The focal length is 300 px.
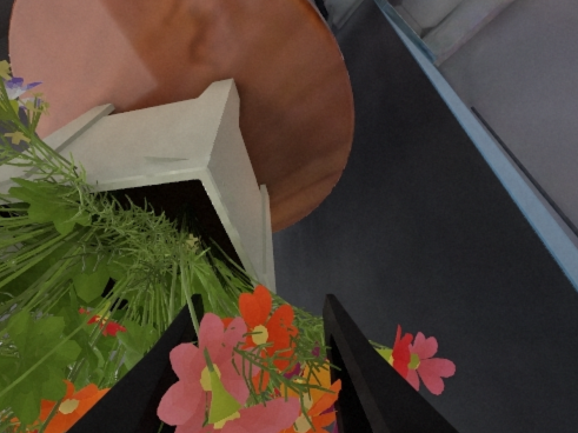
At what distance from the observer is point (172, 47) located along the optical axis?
0.21 m

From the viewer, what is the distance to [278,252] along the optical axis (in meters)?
0.52

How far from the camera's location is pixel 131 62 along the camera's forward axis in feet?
0.71

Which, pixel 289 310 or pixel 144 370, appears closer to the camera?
pixel 144 370

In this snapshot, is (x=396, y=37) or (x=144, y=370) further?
(x=396, y=37)

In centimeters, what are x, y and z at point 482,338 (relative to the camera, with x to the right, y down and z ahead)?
(13.7, 8.8, 22.7)

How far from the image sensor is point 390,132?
425 mm

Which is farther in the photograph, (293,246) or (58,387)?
(293,246)

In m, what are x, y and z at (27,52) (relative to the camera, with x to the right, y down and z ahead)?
(-0.202, -0.127, 0.212)

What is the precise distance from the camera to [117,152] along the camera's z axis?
0.16 metres

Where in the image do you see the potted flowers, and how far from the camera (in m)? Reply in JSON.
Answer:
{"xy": [152, 193], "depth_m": 0.192}

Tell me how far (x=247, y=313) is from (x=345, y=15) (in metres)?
0.91

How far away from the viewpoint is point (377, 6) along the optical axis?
0.68 m

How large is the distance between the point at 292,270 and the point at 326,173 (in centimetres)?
20.8

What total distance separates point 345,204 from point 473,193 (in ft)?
0.56

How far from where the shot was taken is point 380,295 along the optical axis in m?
0.31

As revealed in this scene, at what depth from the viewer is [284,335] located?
0.376 ft

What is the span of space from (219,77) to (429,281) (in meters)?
0.25
